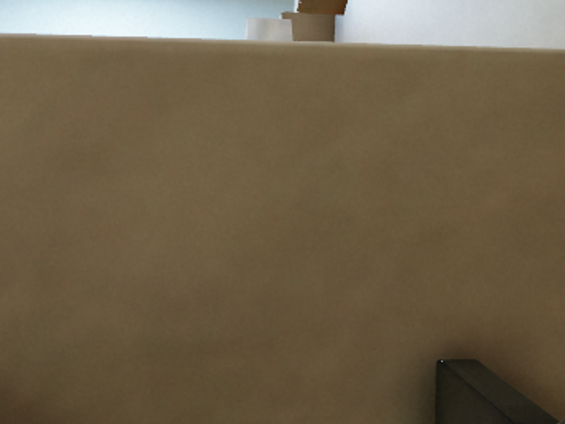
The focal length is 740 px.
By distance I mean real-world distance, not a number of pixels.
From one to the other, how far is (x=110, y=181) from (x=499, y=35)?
580 millimetres

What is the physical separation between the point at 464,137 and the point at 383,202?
18mm

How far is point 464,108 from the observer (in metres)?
0.13

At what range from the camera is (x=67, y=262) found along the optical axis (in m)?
0.13

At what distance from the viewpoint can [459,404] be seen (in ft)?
0.39

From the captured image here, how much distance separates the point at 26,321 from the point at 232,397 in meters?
0.04

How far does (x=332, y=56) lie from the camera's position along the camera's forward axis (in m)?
0.13

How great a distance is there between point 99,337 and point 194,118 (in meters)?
0.04

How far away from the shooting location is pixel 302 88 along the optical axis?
5.07 inches

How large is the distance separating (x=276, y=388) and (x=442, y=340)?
0.03m

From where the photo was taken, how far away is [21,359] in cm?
12.6

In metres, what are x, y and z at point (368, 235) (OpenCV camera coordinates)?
(0.015, 0.004, 0.131)

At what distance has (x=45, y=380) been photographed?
12.6cm

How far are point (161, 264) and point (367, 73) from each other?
4.9cm

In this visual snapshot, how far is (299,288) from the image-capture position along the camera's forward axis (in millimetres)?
130

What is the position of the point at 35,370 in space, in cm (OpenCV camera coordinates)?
(-4.3, 2.8, 12.6)

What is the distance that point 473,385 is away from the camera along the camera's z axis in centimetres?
11.6

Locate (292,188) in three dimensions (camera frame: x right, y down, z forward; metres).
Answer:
(0.002, -0.004, 0.129)
